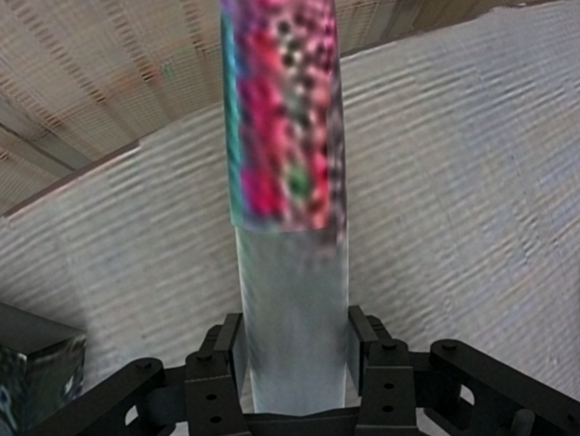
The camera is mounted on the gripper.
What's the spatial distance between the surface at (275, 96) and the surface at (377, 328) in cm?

9.0

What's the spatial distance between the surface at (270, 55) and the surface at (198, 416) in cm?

9.6

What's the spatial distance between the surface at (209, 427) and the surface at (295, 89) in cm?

9.0

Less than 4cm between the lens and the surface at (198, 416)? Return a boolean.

false

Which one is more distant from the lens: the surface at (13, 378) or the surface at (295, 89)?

surface at (13, 378)

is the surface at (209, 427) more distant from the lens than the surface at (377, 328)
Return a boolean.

false

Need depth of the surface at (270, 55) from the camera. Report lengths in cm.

10.1

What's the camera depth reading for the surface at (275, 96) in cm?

10.3

